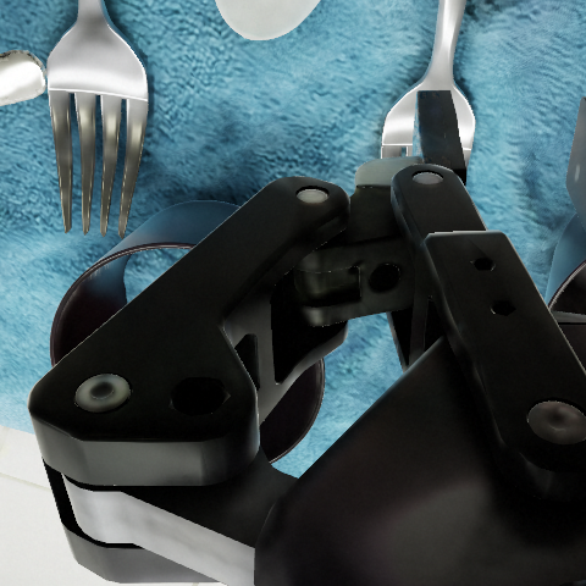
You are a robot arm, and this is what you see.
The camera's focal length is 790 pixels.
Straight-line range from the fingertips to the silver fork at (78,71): 143mm.
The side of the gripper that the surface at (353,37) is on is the left.
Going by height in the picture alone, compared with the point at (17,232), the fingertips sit higher.
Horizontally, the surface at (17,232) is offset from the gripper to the left.
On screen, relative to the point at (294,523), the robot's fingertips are higher.
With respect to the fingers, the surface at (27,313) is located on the left.
